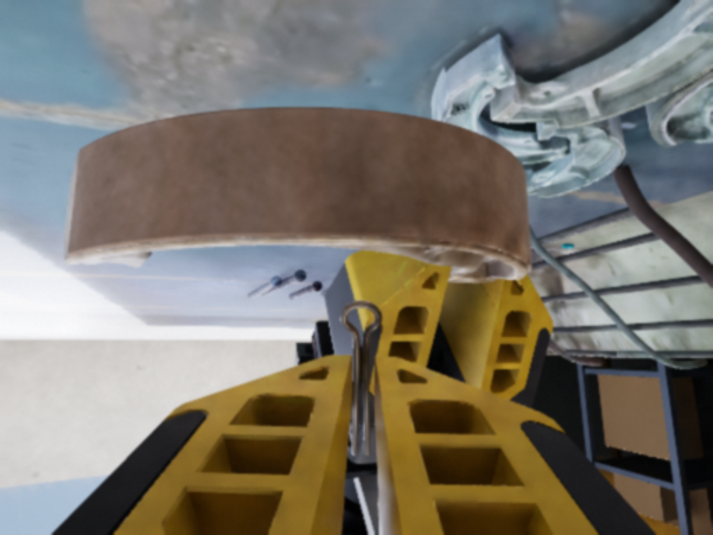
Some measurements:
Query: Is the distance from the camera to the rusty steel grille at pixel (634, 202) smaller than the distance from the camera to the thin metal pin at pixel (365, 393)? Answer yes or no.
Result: no
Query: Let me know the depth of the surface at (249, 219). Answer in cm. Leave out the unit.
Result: 7.4
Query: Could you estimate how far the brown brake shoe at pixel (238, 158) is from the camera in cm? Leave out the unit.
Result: 7.6
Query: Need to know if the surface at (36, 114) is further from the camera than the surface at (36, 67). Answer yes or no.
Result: yes
